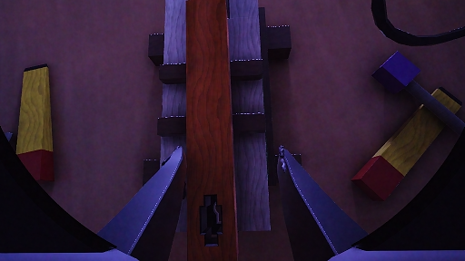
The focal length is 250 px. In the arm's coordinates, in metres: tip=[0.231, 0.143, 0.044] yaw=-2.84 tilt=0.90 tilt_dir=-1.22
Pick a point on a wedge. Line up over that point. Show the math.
Wedge: at (390, 159)
Going straight down, the gripper lands at: (236, 165)
Gap right in the picture: about 0.134 m
Gap up in the picture: about 0.009 m
Picture right, in the arm's axes = (cos(yaw), sin(yaw)) = (cos(-2.84), sin(-2.84)) = (-0.955, -0.297)
Picture up, in the arm's axes = (-sin(yaw), cos(yaw)) = (0.297, -0.955)
Move = gap right * picture right + gap up * picture up = 0.134 * (-0.955, -0.297) + 0.009 * (0.297, -0.955) = (-0.125, -0.048) m
Target = tip + move = (0.231, 0.143) + (-0.125, -0.048) = (0.106, 0.095) m
Distance to move = sqrt((-0.125)^2 + (-0.048)^2) = 0.134 m
Lined up already (within 0.02 m)? 0.134 >= 0.02, so no
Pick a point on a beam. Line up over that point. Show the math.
Beam: at (207, 54)
Going straight down, the gripper lands at: (236, 165)
Gap right in the picture: about -0.016 m
Gap up in the picture: about 0.066 m
Picture right, in the arm's axes = (cos(yaw), sin(yaw)) = (cos(-2.84), sin(-2.84)) = (-0.955, -0.297)
Picture up, in the arm's axes = (-sin(yaw), cos(yaw)) = (0.297, -0.955)
Move = gap right * picture right + gap up * picture up = -0.016 * (-0.955, -0.297) + 0.066 * (0.297, -0.955) = (0.035, -0.058) m
Target = tip + move = (0.231, 0.143) + (0.035, -0.058) = (0.266, 0.085) m
Distance to move = sqrt(0.035^2 + (-0.058)^2) = 0.068 m
Lined up already (within 0.02 m)? 0.068 >= 0.02, so no
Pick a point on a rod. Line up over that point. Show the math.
Rod: at (399, 65)
Going straight down, the gripper lands at: (236, 165)
Gap right in the picture: about 0.149 m
Gap up in the picture: about 0.096 m
Picture right, in the arm's axes = (cos(yaw), sin(yaw)) = (cos(-2.84), sin(-2.84)) = (-0.955, -0.297)
Picture up, in the arm's axes = (-sin(yaw), cos(yaw)) = (0.297, -0.955)
Move = gap right * picture right + gap up * picture up = 0.149 * (-0.955, -0.297) + 0.096 * (0.297, -0.955) = (-0.114, -0.136) m
Target = tip + move = (0.231, 0.143) + (-0.114, -0.136) = (0.117, 0.007) m
Distance to move = sqrt((-0.114)^2 + (-0.136)^2) = 0.177 m
Lined up already (within 0.02 m)? 0.177 >= 0.02, so no
